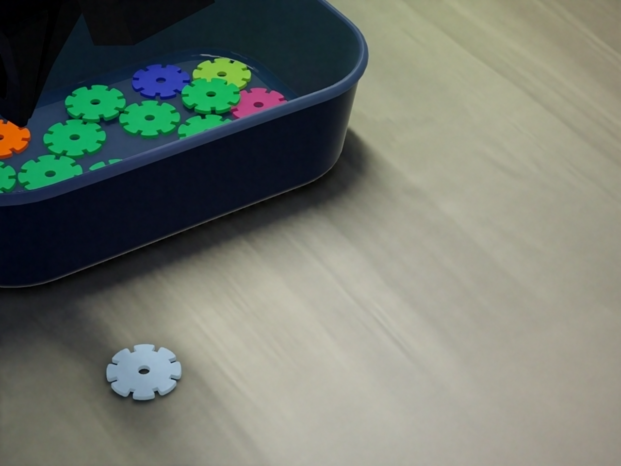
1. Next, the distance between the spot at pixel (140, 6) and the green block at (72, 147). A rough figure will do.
around 26 cm
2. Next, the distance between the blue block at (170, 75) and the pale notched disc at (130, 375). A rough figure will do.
around 24 cm
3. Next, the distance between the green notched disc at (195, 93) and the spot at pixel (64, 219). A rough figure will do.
around 17 cm
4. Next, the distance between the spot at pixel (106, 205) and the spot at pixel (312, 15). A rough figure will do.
around 18 cm
